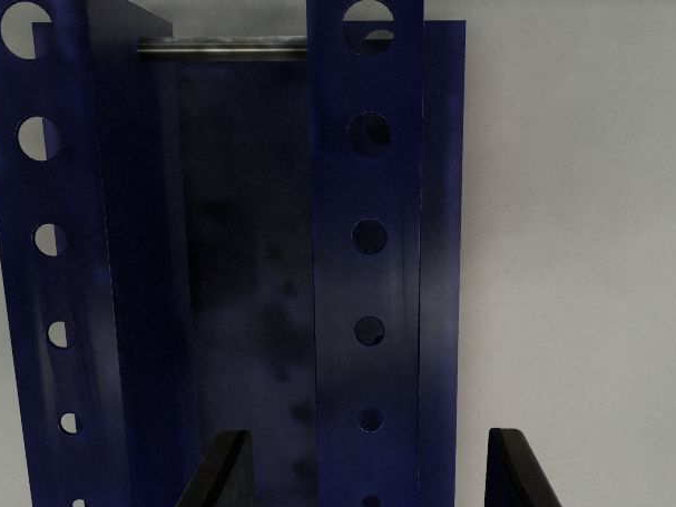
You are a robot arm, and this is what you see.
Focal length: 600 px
(1) Determine the axial distance between the fingertips and the surface at <278, 398>.
[1] 4 inches
[2] 6 inches
Solution: [1]
(2) Give me the side offset to the surface at <134, 257>, measured from the fingertips.
[1] left 2 inches
[2] right 2 inches
Solution: [1]
(3) Left or right: where is the surface at <278, 398> relative to the jaws?
[1] right
[2] left
Solution: [2]
(4) For the tool to point directly at the surface at <134, 257>, does it move up or down in the camera picture?
[1] down
[2] up
Solution: [2]
(5) How far off is the surface at <134, 257> from whoever took this picture?
[1] 6 inches
[2] 9 inches
Solution: [1]
